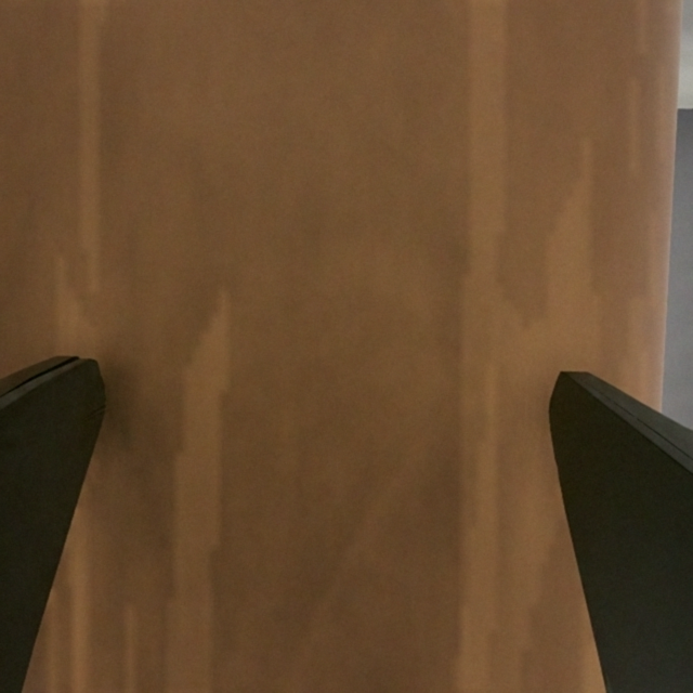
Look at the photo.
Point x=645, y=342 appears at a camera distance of 195 mm.
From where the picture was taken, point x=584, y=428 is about 135 mm away.
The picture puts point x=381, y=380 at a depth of 156 mm.
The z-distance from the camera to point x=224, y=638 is 163 mm.
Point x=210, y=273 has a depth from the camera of 152 mm.
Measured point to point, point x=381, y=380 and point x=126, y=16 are 85 mm apart.
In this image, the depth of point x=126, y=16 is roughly 149 mm.
